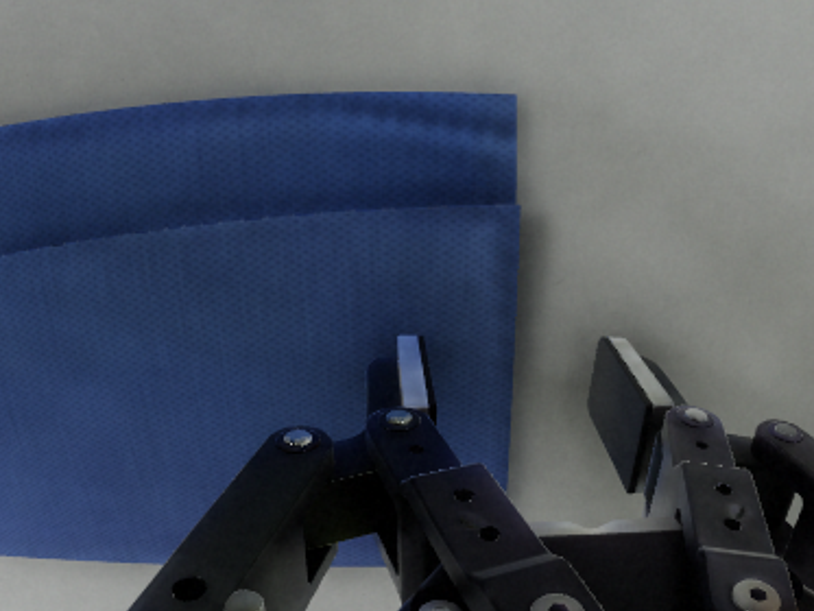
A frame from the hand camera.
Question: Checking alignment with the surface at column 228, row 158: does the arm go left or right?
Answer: My answer: left.

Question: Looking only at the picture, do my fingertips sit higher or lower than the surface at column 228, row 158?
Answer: The fingertips are lower in the picture.

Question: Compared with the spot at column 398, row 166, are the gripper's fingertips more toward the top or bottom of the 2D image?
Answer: The gripper's fingertips are closer to the bottom edge than the spot at column 398, row 166.

